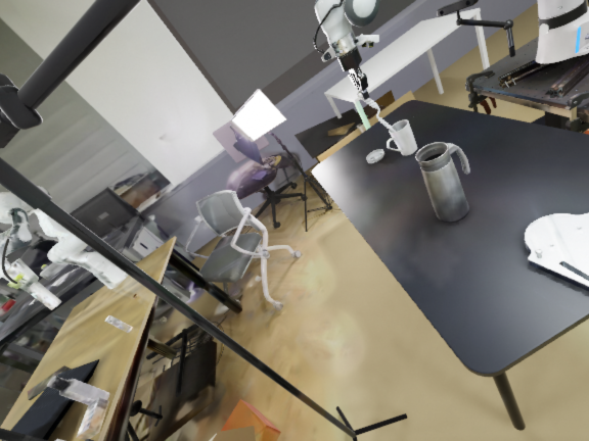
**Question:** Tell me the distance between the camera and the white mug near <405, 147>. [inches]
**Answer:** Its depth is about 45.1 inches.

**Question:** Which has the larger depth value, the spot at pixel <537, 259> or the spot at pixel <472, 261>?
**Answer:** The spot at pixel <472, 261>.

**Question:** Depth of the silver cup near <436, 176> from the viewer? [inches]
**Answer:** Estimated at 28.2 inches.

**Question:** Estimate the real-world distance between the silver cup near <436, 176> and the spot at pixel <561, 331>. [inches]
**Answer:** About 16.5 inches apart.

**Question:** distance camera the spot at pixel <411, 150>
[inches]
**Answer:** I'd say 45.3 inches.

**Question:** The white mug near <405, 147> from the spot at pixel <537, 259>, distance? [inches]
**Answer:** I get 27.4 inches.

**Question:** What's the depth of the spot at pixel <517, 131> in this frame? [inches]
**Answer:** 35.2 inches.

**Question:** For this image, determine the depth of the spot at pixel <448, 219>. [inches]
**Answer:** Its depth is about 31.4 inches.

